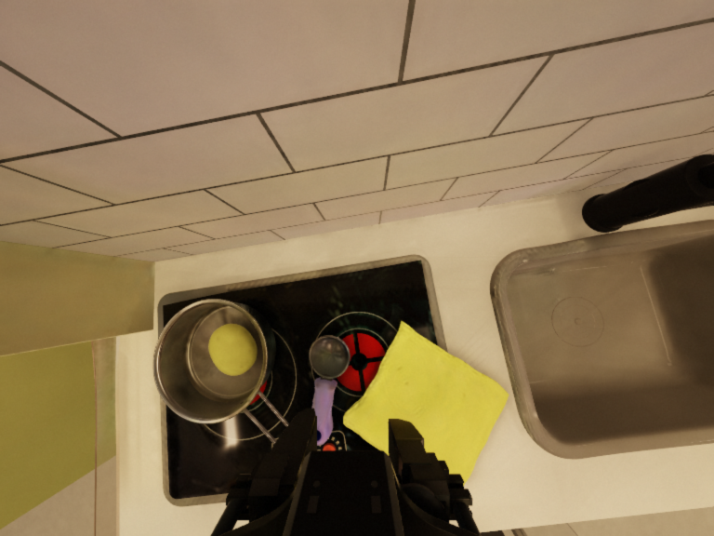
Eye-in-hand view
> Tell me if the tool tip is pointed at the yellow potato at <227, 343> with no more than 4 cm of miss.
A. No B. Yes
A
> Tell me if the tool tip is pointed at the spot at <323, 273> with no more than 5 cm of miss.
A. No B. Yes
A
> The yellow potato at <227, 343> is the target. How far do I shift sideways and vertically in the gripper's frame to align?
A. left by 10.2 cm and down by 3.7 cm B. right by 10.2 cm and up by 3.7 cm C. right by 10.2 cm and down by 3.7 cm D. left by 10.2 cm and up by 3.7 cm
D
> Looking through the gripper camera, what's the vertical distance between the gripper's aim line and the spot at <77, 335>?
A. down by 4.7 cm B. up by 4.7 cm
B
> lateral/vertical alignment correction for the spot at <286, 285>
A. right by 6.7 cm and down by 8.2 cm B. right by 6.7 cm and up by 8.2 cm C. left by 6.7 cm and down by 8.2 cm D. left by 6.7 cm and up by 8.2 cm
D
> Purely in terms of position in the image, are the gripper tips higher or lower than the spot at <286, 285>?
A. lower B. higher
A
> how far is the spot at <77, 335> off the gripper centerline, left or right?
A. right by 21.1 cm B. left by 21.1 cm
B
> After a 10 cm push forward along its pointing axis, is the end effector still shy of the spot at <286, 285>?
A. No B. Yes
A
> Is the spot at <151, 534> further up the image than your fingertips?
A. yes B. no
B
